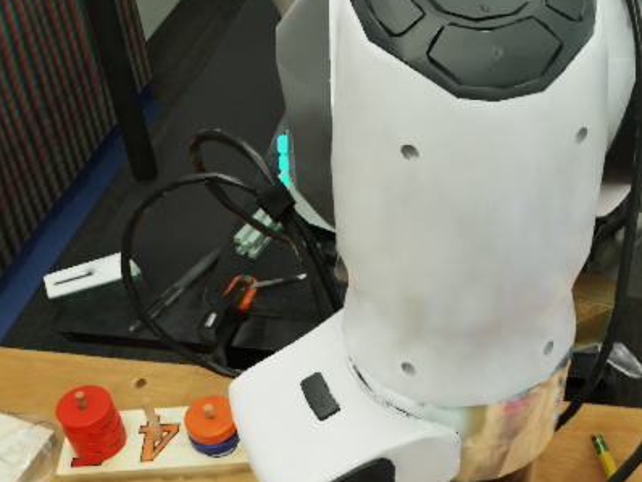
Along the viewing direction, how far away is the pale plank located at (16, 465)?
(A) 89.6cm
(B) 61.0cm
(B)

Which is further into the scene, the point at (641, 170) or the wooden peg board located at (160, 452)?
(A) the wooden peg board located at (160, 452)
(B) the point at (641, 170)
(A)

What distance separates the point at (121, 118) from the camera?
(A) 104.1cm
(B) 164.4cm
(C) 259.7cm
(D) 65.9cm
(A)

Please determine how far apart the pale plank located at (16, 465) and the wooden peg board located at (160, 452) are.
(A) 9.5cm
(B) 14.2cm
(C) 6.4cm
(A)

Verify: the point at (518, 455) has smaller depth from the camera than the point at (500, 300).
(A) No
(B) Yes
(A)

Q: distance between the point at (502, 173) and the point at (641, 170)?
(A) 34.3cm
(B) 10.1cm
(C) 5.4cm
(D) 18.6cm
(B)

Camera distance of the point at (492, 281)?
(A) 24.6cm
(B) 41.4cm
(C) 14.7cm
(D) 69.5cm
(A)

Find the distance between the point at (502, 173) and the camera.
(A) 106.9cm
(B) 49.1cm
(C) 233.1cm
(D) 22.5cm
(D)

